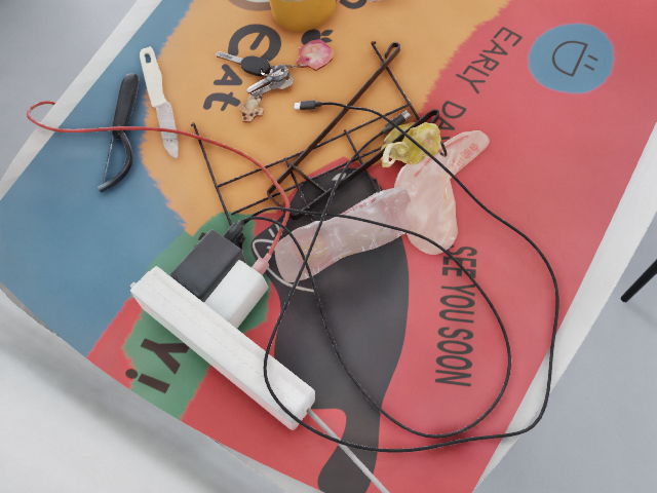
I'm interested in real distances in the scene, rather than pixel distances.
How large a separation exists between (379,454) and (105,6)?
1.711 metres

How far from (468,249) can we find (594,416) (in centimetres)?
78.4

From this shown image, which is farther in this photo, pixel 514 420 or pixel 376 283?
pixel 376 283

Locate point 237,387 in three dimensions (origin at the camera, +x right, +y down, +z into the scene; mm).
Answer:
(-83, 130, 555)

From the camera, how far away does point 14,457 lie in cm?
34.2

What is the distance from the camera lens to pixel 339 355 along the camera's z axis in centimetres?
55.0

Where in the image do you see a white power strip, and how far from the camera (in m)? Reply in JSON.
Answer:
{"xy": [179, 309], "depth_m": 0.523}

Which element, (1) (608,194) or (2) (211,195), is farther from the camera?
(2) (211,195)

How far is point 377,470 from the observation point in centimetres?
51.1

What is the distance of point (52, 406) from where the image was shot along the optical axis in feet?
1.738

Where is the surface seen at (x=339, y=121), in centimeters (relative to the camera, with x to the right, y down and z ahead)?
(1.2, -13.5, 65.5)

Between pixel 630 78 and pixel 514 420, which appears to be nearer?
pixel 514 420

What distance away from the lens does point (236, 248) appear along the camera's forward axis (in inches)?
22.15

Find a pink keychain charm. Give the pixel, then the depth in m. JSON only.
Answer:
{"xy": [320, 51], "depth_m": 0.693}

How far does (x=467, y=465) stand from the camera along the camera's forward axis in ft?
1.650

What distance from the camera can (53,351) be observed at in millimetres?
884

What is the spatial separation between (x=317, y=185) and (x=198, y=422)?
0.833ft

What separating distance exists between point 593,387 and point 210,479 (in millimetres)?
845

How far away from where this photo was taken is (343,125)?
25.68 inches
